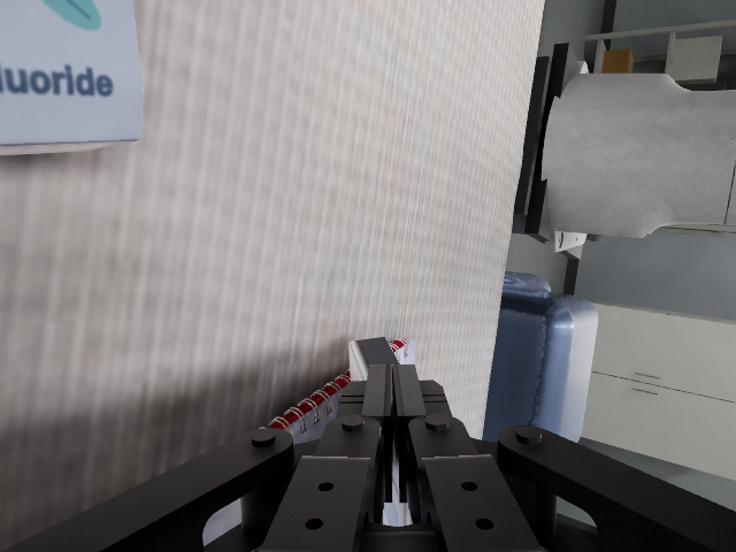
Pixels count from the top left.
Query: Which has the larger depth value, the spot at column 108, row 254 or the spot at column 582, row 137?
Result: The spot at column 582, row 137
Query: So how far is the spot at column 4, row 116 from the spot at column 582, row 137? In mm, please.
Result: 438 millimeters
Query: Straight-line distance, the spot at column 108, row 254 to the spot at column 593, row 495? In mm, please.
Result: 128 millimeters
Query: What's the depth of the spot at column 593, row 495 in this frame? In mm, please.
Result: 87 millimeters
